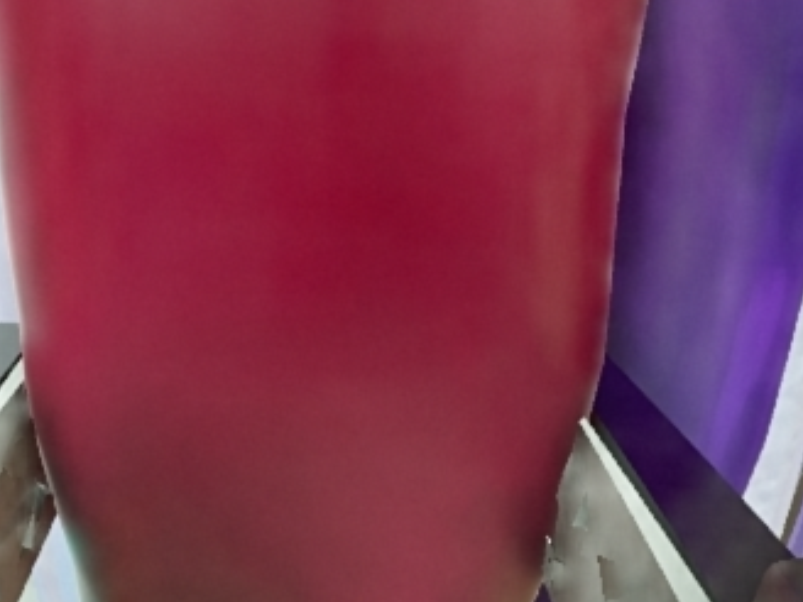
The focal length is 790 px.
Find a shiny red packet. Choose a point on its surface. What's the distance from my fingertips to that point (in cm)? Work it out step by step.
Where the fingertips would meet: pixel (290, 414), depth ≈ 7.2 cm
Shiny red packet: pixel (383, 287), depth ≈ 5.0 cm
Ahead = object depth − fingertip depth = 5.0 − 7.2 = -2.2 cm
Right of the fingertips ≈ 0.7 cm
Down from the fingertips ≈ -1.2 cm
Total distance = √(ahead² + right² + down²) = √((-2.2)² + 0.7² + (-1.2)²) = 2.6 cm
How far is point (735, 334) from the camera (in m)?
0.08
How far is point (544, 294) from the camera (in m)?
0.05
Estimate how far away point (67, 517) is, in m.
0.06
